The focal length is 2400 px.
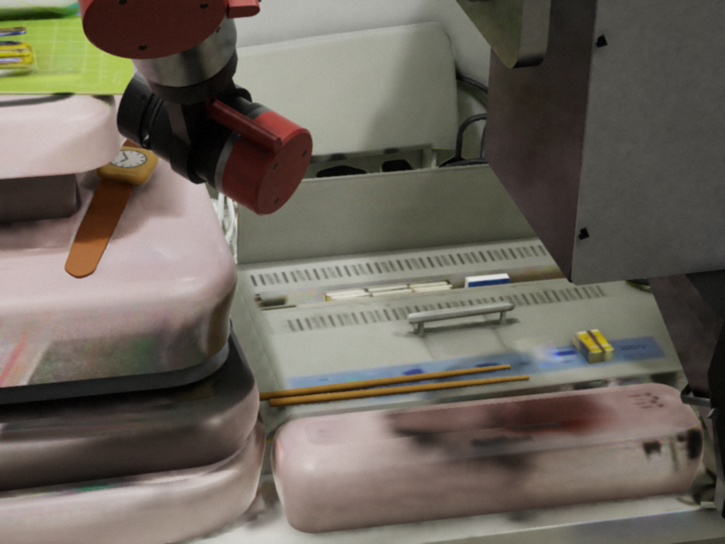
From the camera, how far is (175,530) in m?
1.82

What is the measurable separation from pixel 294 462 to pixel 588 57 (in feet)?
2.10

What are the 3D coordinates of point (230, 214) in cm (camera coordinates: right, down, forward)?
(-12.1, -5.3, 219.9)

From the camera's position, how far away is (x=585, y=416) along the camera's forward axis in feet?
6.17

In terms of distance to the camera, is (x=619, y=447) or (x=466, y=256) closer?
(x=619, y=447)

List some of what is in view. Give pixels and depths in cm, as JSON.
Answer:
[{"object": "small yellow block", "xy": [601, 350], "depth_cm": 197.0}, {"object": "pink rounded box", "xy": [532, 471], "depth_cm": 185.7}, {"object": "brown strap watch", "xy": [136, 171], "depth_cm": 184.1}, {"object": "orange-brown chopstick", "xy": [420, 376], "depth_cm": 193.7}, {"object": "orange-brown chopsticks", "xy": [329, 398], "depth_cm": 190.5}]

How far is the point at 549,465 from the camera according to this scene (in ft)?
6.10

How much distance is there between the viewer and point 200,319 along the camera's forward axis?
175.5 cm

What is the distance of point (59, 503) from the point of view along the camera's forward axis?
5.837ft

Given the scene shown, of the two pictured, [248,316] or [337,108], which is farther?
[337,108]

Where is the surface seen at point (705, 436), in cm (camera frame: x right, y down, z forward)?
(28.3, 13.6, 197.8)

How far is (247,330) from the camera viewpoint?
2.01m

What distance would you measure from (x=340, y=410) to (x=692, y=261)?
605 millimetres

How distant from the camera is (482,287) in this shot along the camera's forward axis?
2.08m

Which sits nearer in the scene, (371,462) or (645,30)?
(645,30)

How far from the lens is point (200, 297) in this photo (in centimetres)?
174.8

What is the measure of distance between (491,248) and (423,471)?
35.1 cm

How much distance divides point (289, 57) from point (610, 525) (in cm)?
59.8
